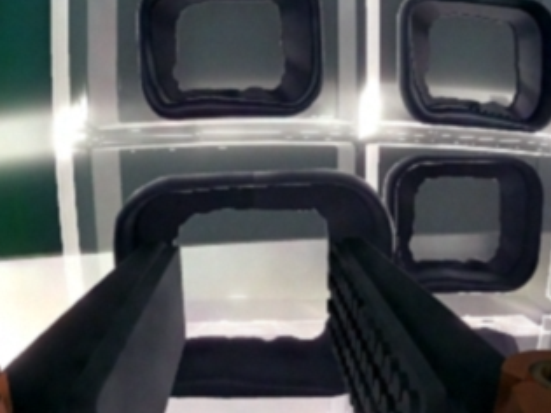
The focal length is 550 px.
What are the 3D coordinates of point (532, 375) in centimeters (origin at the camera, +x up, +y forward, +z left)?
(-1.2, 3.7, -2.0)

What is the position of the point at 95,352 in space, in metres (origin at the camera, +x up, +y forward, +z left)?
(-0.015, 0.055, 0.020)

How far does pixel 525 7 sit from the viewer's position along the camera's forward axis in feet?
0.53

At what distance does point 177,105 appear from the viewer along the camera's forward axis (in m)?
0.15

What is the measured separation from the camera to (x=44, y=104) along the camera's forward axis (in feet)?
0.56

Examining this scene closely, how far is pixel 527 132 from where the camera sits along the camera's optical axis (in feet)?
0.53

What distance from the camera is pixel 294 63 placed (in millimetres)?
165

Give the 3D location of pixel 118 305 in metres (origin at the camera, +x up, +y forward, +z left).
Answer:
(-0.013, 0.069, 0.021)

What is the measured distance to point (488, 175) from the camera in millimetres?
173

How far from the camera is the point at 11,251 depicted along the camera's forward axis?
0.18 meters

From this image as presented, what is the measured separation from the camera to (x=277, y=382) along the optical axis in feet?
0.34

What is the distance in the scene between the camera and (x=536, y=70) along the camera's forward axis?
16.8 centimetres
